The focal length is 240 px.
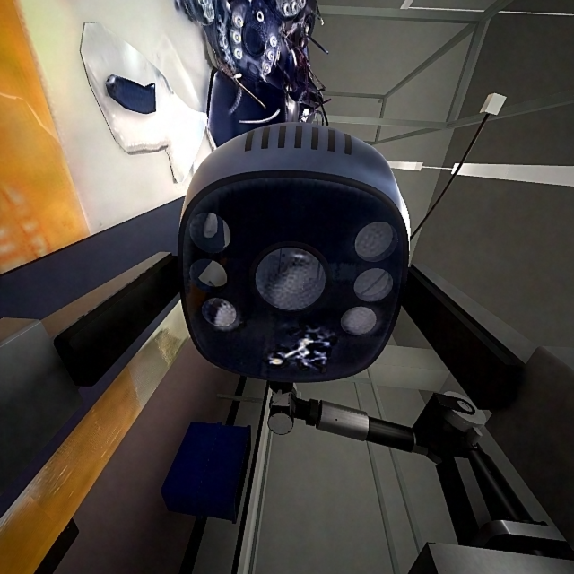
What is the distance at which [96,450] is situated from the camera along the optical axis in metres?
0.166

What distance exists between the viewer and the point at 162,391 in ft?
5.512

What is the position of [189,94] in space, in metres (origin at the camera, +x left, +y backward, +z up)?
(0.101, -0.248, 0.200)

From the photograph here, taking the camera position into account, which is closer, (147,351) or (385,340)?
(385,340)

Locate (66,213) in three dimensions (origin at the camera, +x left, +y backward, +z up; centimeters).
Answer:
(12.0, -13.0, 4.0)

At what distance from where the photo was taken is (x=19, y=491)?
116mm

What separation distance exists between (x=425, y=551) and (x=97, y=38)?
0.597 m

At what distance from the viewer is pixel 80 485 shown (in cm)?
15.5

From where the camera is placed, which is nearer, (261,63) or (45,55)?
(45,55)

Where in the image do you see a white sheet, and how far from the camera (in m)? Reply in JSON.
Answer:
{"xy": [169, 126], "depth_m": 0.212}

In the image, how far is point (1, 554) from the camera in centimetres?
11.4

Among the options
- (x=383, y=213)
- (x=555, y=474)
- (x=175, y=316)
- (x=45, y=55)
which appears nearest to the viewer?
(x=555, y=474)

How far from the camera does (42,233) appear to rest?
0.119m

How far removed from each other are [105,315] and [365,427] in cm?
64.5

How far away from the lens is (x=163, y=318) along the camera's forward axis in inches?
9.11

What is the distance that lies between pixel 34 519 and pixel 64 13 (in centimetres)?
26.3

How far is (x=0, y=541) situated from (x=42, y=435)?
0.150 meters

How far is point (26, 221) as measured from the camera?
11.2 centimetres
